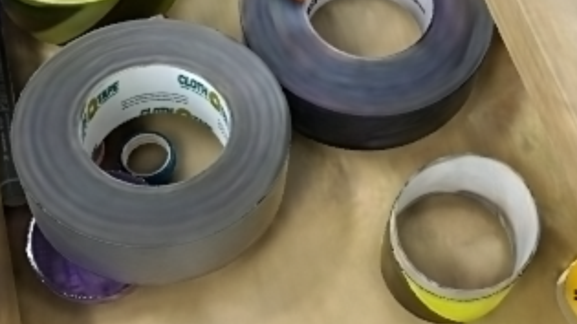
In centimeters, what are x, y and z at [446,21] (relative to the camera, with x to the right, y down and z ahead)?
(9.6, -8.6, 51.5)

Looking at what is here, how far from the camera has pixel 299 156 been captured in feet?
1.75

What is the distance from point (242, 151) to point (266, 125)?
0.02 m

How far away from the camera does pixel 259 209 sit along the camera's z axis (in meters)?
0.46

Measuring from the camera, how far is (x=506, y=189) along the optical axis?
480 mm

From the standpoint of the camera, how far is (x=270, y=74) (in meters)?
0.49

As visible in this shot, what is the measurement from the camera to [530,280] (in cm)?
49.9

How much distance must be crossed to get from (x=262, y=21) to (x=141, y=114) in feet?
0.30

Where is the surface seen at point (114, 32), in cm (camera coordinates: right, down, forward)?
(-9.6, -7.4, 50.0)

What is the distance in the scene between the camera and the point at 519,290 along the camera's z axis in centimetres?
49.7

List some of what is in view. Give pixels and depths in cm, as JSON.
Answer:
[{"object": "grey duct tape roll", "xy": [169, 224], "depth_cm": 44.5}, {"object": "purple tape", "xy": [97, 288], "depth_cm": 48.5}]

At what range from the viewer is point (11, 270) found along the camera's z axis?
0.51 metres

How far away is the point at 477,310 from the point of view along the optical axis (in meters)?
0.47
